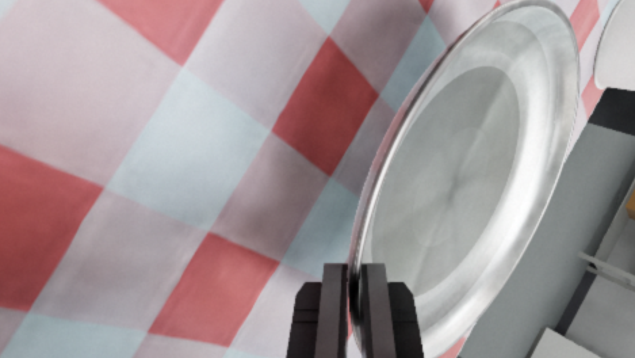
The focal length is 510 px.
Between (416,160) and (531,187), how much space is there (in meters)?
0.094

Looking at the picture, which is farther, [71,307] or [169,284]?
[169,284]

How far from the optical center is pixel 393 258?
0.176 meters

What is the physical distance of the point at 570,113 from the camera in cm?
20.9

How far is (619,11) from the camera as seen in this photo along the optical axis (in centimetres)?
35.4

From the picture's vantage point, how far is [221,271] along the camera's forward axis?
0.187 metres

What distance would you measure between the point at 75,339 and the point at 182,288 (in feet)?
0.115

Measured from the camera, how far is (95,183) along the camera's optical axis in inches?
5.67

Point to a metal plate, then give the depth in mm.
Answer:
[447, 201], 190 mm

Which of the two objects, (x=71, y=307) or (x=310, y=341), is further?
(x=71, y=307)

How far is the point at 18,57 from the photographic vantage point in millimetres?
121

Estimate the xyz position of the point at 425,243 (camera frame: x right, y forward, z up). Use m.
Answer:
(0.041, 0.190, -0.024)

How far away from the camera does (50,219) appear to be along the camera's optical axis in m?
0.139

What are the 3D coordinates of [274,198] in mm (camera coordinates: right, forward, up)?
(-16, 192, -7)

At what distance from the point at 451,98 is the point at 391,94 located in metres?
0.056

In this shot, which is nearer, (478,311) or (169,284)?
(169,284)

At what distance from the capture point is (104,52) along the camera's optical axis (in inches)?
5.26
